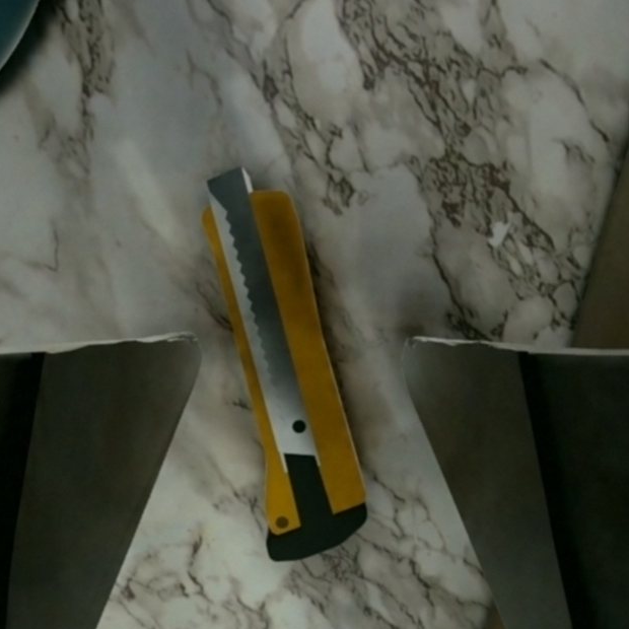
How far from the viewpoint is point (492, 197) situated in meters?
0.099

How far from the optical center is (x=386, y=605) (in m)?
0.132

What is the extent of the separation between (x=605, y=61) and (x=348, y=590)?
0.219m

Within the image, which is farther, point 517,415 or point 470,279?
point 470,279

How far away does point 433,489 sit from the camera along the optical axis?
12.2 centimetres

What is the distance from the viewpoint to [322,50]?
0.287ft

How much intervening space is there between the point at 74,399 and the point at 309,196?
0.276ft

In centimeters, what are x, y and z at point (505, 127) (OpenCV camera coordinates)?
(6.5, -6.5, 9.5)

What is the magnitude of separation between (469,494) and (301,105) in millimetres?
118

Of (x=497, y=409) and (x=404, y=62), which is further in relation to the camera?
(x=404, y=62)

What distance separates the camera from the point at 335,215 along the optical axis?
0.323 feet

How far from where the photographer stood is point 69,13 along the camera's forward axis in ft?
0.269

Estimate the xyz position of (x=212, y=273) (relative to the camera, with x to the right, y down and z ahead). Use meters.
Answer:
(-0.037, -0.016, 0.101)

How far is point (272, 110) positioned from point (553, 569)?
12.5 cm

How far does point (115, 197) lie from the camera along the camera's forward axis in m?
0.094

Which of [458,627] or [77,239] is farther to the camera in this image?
[458,627]

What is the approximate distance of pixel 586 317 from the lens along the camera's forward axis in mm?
103

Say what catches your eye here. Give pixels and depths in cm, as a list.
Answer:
- yellow utility knife (268,328): 8.9 cm
